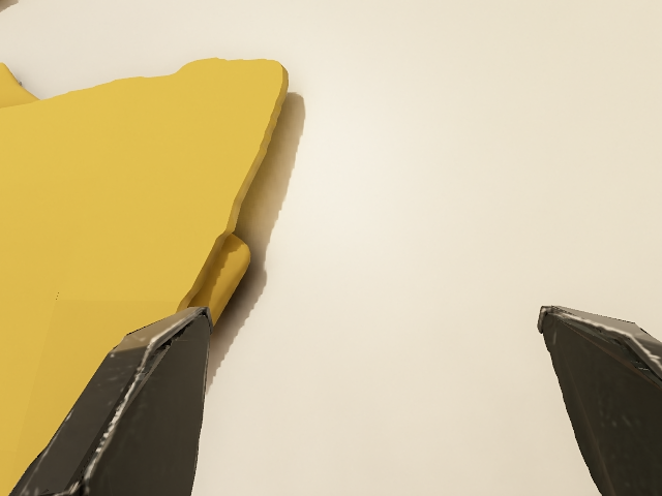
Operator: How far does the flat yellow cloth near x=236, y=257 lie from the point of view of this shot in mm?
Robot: Around 208 millimetres
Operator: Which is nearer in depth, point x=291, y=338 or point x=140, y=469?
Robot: Point x=140, y=469
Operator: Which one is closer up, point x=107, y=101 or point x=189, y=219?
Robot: Point x=189, y=219
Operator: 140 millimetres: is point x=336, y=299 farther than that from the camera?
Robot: Yes
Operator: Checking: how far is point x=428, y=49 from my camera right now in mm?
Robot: Around 229 millimetres
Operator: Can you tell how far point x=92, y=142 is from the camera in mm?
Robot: Around 246 millimetres
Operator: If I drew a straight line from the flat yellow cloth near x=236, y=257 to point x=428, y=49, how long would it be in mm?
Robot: Around 121 millimetres
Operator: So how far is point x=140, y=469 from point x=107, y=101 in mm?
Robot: Around 225 millimetres
